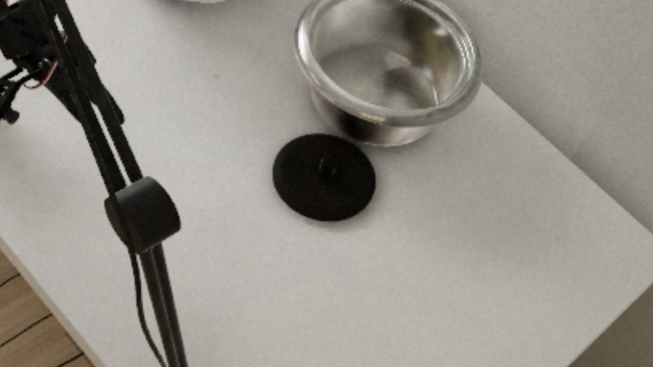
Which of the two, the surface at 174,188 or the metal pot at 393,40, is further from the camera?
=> Farther: the metal pot at 393,40
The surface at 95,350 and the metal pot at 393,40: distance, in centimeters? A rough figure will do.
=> Around 55 centimetres, point to point.
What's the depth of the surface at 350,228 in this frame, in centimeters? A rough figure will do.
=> The depth is 105 centimetres.
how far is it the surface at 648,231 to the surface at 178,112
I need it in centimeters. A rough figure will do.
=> Best guess: 59 centimetres.
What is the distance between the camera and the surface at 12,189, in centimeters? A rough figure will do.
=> 100 centimetres from the camera.
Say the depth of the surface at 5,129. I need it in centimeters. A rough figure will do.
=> That's 105 centimetres.
